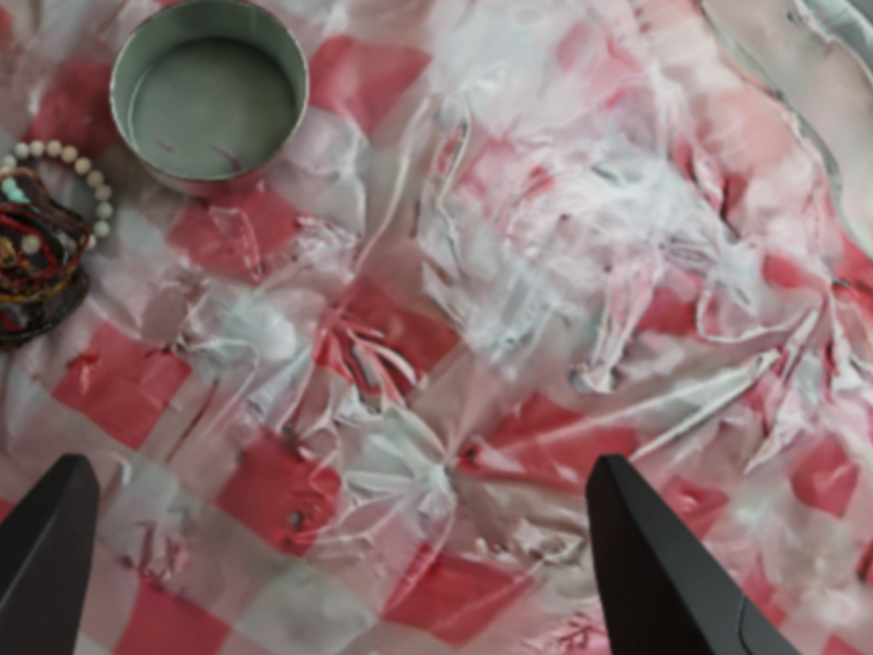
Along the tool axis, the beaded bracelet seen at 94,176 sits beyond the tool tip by 25 cm.
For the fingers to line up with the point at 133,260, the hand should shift 12 cm left.
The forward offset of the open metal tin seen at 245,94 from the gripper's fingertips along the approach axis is 29 cm.
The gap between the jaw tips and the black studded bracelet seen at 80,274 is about 28 cm.
